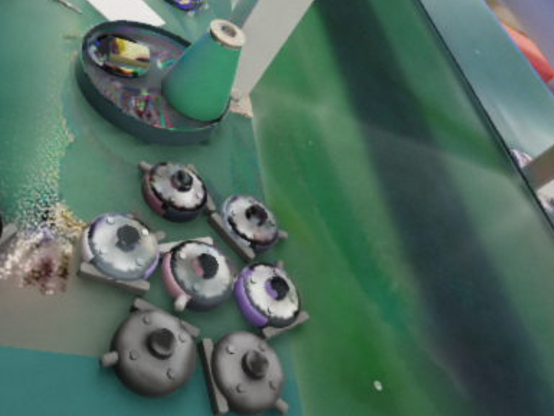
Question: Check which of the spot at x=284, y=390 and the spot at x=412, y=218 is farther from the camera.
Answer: The spot at x=412, y=218.

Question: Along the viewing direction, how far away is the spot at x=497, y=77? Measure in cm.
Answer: 99.9 cm.

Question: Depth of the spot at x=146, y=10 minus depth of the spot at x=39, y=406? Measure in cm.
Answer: 26.6 cm.

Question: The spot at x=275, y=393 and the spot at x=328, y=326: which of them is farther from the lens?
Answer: The spot at x=328, y=326.

